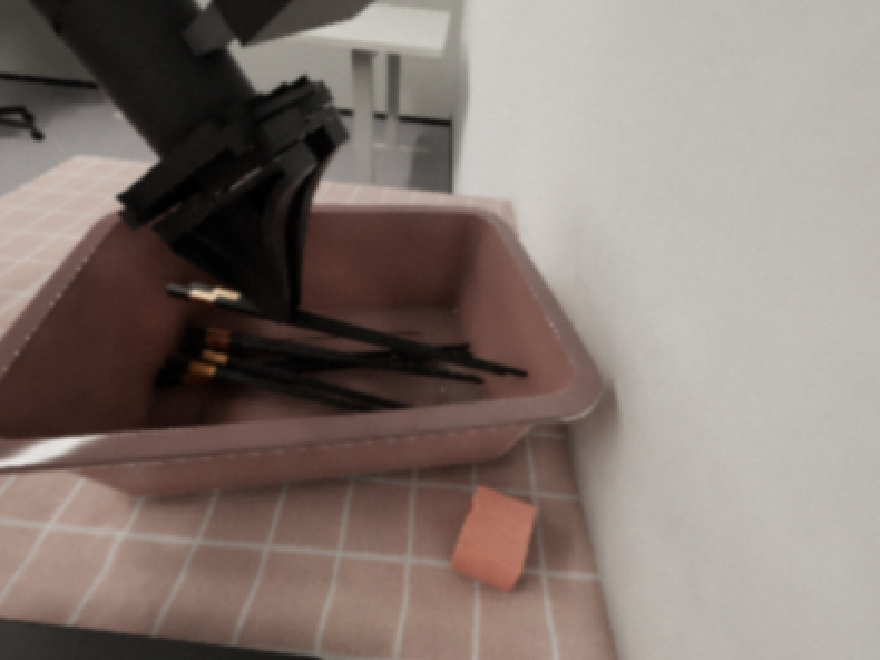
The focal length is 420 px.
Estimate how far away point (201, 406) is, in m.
0.29
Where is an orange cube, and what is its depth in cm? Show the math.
Pixel: (495, 549)
Edges: (481, 581), (510, 497)
Apparent span = √((510 − 481)² + (581 − 497)²) = 89 px
Actual span ≈ 4.6 cm
Depth = focal length × actual span / apparent span = 420 × 4.6 / 89 = 21.7 cm
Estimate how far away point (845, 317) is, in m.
0.11
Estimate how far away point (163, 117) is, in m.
0.18
